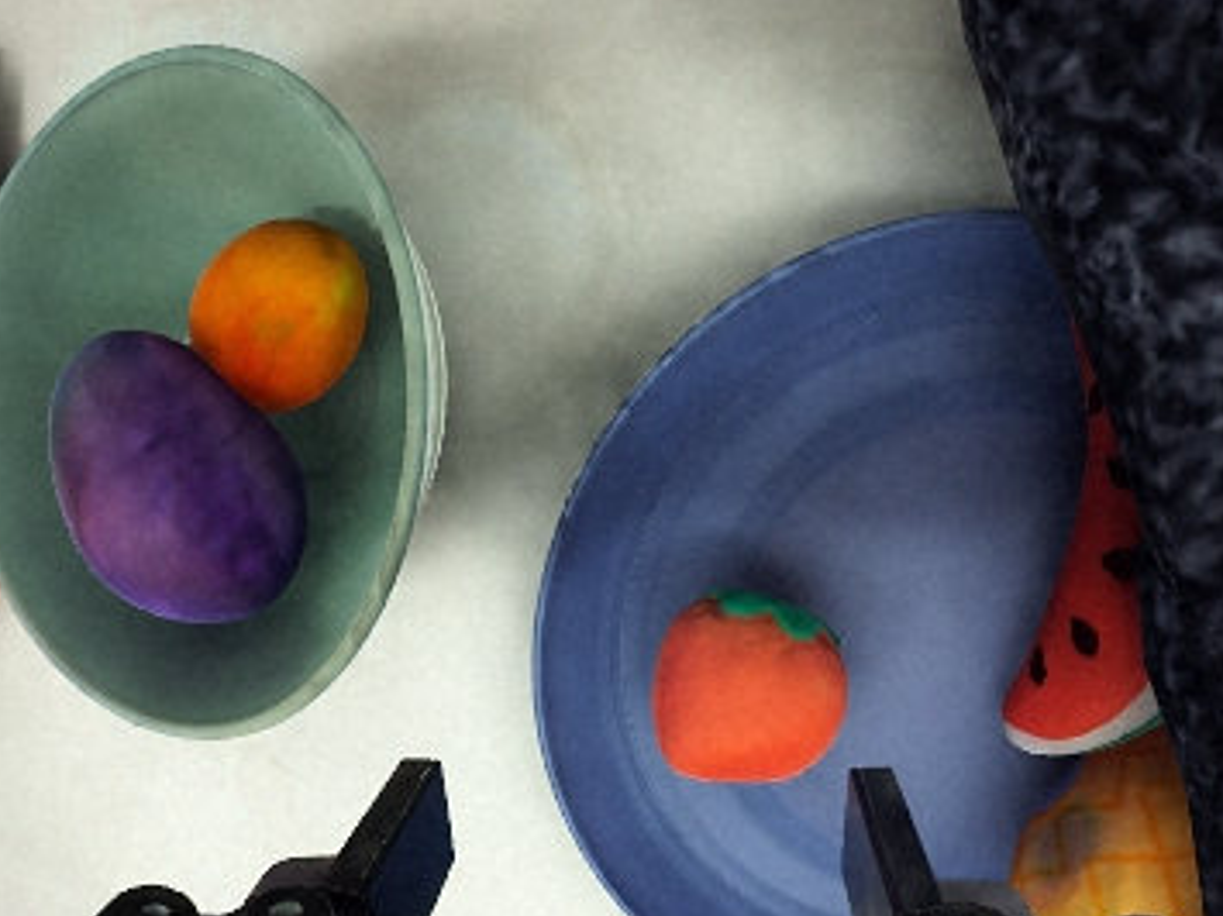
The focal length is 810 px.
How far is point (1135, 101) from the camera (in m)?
0.132
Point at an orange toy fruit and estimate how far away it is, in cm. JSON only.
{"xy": [294, 277], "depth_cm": 17.2}
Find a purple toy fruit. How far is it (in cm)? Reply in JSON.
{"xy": [118, 442], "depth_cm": 15.1}
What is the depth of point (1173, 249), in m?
0.127
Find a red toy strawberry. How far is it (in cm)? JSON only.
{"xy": [766, 669], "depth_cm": 18.2}
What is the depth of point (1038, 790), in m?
0.230
